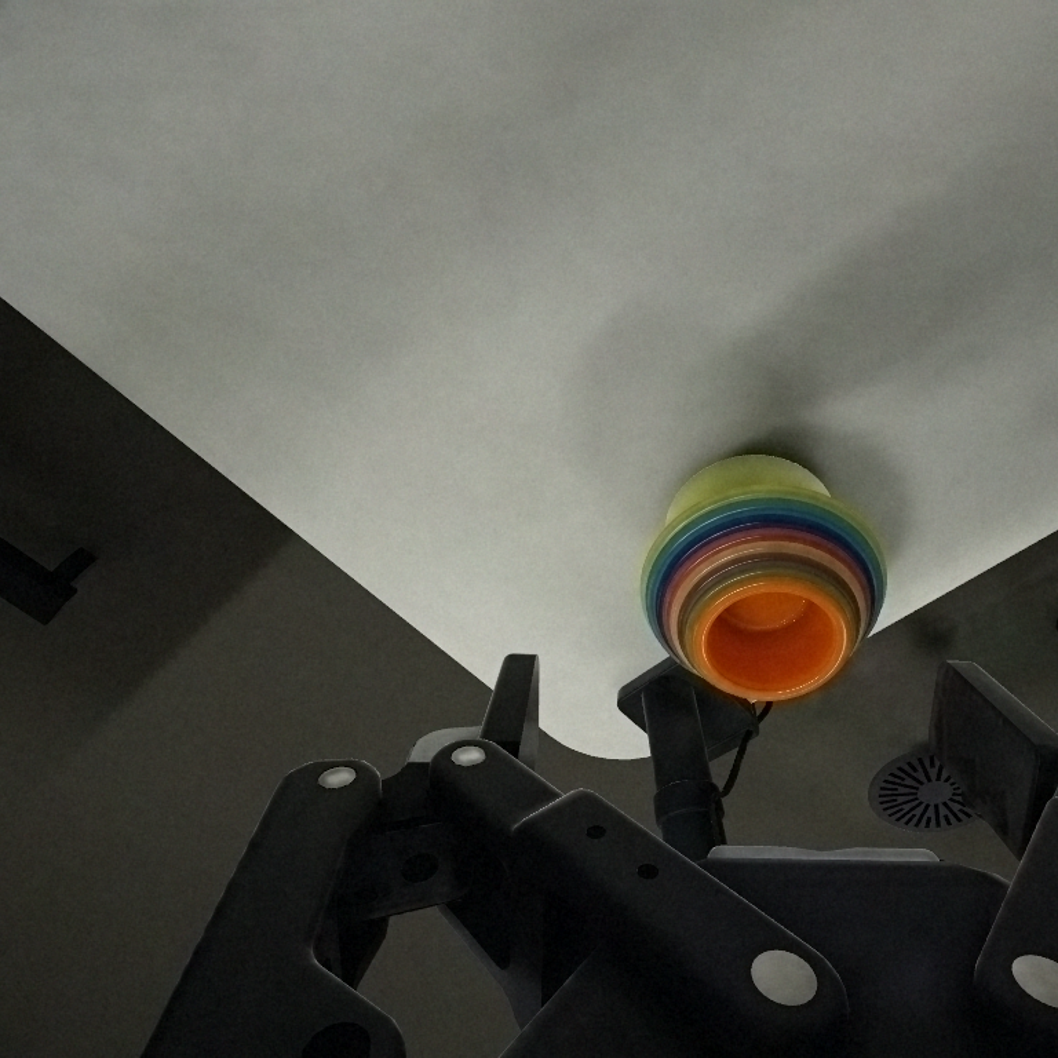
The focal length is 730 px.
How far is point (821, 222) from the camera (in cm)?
23.8
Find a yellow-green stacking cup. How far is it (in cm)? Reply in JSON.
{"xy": [744, 477], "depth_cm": 26.3}
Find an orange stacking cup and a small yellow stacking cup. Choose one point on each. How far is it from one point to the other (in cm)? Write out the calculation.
Orange stacking cup: at (772, 628), depth ~ 26.9 cm
Small yellow stacking cup: at (772, 546), depth ~ 22.9 cm
Offset across the image ~ 3.3 cm
Depth offset = 26.9 - 22.9 = 4.0 cm
Total distance = sqrt(offset across the image**2 + depth offset**2) = sqrt(3.3**2 + 4.0**2) = 5.2 cm
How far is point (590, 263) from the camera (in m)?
0.250
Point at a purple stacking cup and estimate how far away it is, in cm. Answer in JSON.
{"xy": [846, 588], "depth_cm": 23.1}
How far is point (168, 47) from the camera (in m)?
0.226
